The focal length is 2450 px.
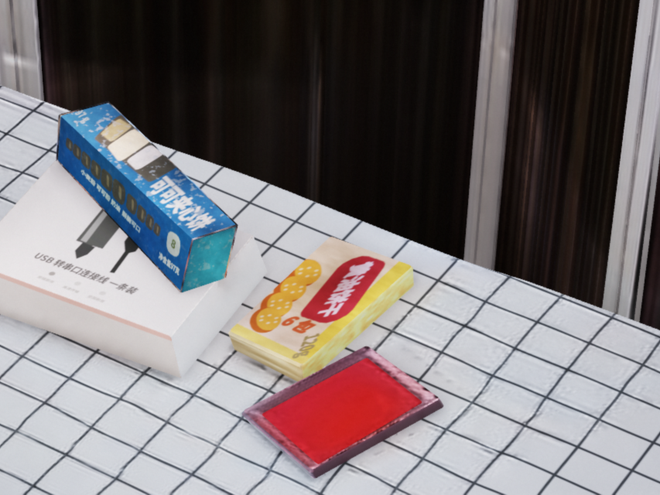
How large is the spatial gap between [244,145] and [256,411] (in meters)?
0.643

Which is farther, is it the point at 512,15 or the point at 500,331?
the point at 512,15

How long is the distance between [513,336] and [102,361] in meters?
0.346

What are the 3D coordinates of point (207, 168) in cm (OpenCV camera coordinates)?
(-11.1, -7.2, 222.5)

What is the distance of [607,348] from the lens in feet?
6.746

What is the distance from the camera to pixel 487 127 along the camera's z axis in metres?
2.643

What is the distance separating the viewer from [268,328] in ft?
6.681

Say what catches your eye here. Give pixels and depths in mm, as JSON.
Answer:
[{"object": "yellow snack box", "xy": [284, 323], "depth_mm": 2041}, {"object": "blue long box", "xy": [101, 137], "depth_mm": 2105}, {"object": "white cardboard box", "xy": [128, 301], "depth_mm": 2018}]

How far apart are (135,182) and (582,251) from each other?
0.474 metres

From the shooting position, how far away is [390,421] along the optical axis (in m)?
1.969

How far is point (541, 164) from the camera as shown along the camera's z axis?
246.1 centimetres

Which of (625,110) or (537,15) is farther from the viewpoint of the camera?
(537,15)

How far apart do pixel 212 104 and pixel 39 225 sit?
46.8 cm

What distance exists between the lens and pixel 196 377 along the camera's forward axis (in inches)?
79.46

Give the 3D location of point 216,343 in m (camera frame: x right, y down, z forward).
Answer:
(-0.095, 0.080, 2.050)

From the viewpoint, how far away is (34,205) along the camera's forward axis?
210.8 centimetres

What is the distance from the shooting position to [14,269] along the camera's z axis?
2.045 meters

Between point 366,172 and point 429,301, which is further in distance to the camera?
point 366,172
